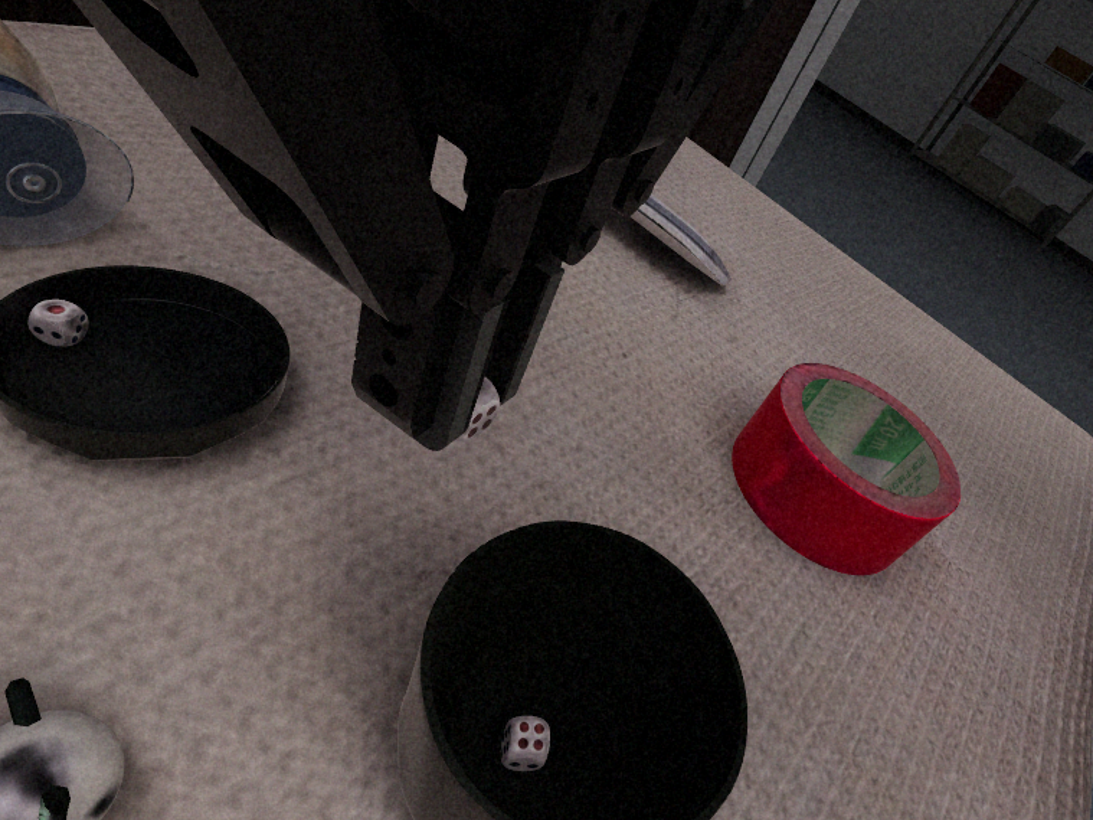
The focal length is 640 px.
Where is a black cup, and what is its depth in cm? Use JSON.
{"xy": [542, 613], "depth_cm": 18.7}
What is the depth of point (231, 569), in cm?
18.9
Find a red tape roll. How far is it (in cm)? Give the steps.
Position in the image: (812, 447)
Edge pixels: (757, 408), (925, 534)
Apparent size = √((925 - 757)² + (534 - 408)²) = 210 px
Real size ≈ 9.3 cm
Distance from the camera = focal length · real size / apparent size = 640 · 9.3 / 210 = 28.3 cm
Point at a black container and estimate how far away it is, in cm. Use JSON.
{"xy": [143, 349], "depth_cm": 21.9}
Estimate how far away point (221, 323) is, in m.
0.242
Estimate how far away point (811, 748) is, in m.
0.226
